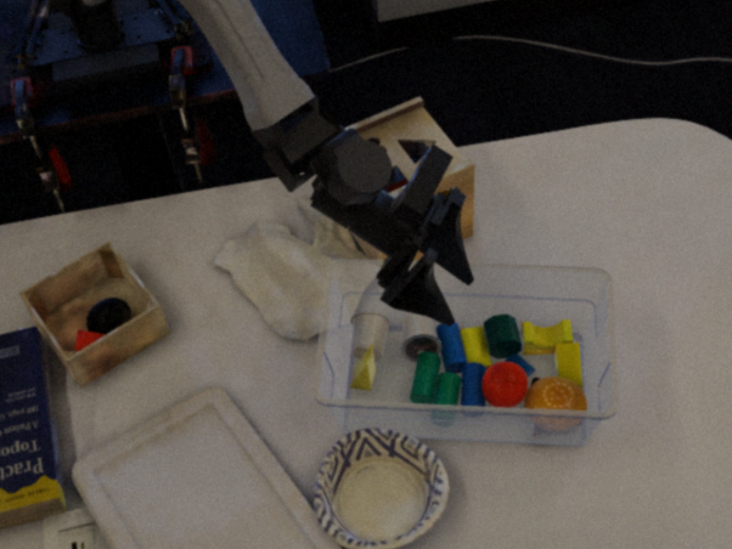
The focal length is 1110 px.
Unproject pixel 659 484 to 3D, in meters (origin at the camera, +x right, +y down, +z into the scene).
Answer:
(0.332, 0.237, 1.253)

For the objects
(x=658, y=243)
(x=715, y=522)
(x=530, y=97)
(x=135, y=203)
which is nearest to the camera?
(x=715, y=522)

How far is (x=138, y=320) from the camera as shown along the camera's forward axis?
135.9cm

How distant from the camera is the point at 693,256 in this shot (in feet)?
4.724

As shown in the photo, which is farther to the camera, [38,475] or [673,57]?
[673,57]

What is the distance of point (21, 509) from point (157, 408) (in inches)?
7.82

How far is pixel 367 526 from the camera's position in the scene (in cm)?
124.1

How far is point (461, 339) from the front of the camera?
1.358 metres

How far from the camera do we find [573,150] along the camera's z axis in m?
1.565

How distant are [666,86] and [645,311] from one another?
56.24 inches

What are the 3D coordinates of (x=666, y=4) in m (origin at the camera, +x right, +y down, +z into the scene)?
(0.779, -0.700, 2.855)

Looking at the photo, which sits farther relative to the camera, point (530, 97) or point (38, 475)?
point (530, 97)

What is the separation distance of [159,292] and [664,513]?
689 millimetres

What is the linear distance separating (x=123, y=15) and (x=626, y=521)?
93.5 centimetres

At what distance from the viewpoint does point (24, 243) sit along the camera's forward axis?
59.97 inches

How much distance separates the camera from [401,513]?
124.9 cm

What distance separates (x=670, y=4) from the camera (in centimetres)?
285.5
